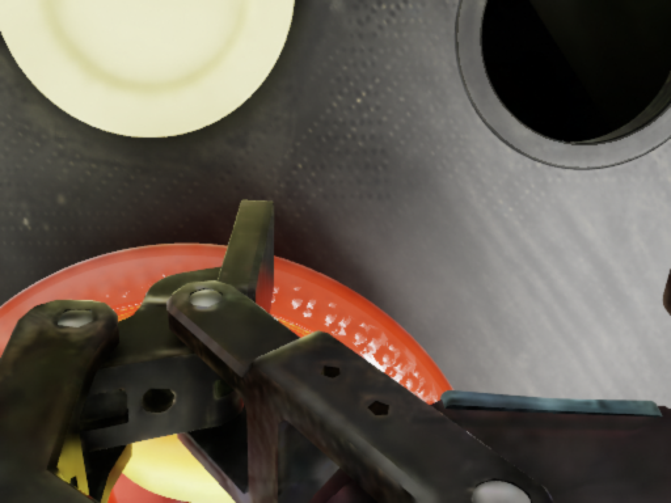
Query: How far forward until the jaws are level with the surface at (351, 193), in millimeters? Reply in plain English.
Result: I'd say 80 mm.
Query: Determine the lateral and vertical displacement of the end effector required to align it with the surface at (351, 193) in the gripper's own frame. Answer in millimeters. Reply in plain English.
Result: To line the gripper up with the surface at (351, 193) in its own frame, it should move 25 mm left and 27 mm down.
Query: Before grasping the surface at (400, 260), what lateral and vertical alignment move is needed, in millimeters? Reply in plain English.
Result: Just 8 mm left and 50 mm down.
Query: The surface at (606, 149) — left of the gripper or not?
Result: no
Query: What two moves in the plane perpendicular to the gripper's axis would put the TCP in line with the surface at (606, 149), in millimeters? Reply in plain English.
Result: In the tool frame, pointing the fingers straight at the surface at (606, 149) calls for a shift of 60 mm right and 13 mm down.
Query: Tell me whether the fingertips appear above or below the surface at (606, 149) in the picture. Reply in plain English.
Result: The fingertips appear below the surface at (606, 149) in the picture.
